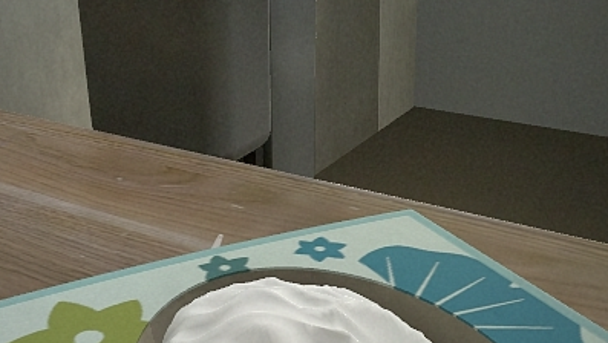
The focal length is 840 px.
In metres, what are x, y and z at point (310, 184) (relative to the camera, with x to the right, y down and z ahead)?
(0.004, 0.009, 0.547)

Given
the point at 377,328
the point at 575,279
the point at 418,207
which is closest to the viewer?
the point at 377,328

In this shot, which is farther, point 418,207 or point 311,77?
point 311,77

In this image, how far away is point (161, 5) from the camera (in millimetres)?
715

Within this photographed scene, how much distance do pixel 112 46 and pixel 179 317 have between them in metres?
0.643

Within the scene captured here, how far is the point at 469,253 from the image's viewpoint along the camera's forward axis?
0.617 feet

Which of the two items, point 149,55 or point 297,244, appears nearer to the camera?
point 297,244

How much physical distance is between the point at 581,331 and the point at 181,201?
385 mm

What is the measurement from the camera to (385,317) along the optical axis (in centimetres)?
15.0

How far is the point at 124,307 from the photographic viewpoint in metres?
0.161

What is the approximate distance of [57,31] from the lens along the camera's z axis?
1675 millimetres

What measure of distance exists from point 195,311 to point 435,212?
37.4 cm

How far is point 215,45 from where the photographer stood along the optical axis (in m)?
0.708

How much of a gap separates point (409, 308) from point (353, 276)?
0.044ft

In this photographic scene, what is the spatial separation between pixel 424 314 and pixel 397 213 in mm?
41

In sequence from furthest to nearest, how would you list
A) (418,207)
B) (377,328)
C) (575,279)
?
(418,207) → (575,279) → (377,328)

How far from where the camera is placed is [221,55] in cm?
71.3

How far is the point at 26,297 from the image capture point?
0.164m

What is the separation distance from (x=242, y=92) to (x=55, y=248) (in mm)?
314

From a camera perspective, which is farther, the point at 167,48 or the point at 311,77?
the point at 311,77

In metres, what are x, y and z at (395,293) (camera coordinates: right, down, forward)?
(0.019, 0.025, 0.173)

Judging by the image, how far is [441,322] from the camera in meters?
0.167

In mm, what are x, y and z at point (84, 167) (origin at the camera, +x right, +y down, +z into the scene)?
(-151, -3, 573)
